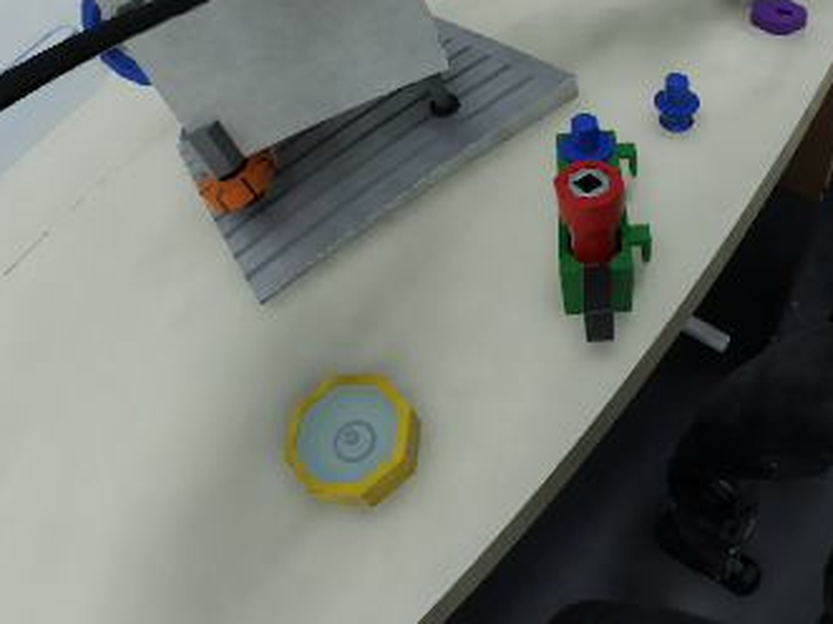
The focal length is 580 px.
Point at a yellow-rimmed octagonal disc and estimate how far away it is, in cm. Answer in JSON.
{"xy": [348, 431], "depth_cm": 19.4}
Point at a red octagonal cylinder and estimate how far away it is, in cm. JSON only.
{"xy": [582, 202], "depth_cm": 17.5}
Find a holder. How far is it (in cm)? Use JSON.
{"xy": [602, 285], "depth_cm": 18.7}
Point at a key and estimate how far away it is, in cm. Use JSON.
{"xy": [783, 18], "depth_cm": 29.8}
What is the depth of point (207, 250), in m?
0.297
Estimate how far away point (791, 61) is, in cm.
28.6
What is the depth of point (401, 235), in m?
0.266
